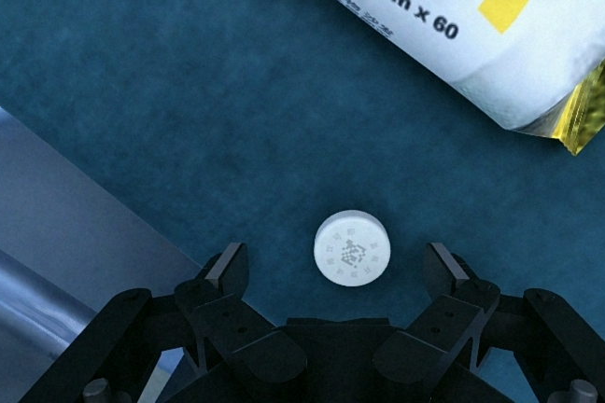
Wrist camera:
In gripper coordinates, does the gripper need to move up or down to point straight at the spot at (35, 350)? down
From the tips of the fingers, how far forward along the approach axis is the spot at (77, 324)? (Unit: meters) 0.07
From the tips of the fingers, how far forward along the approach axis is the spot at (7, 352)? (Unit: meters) 0.04
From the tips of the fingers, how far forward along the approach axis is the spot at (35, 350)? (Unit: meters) 0.05
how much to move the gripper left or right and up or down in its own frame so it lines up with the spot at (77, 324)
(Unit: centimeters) left by 20, down by 9
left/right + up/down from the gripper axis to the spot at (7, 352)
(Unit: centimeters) left by 23, down by 9
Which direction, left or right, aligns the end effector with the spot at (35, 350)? left
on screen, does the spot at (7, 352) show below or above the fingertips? below
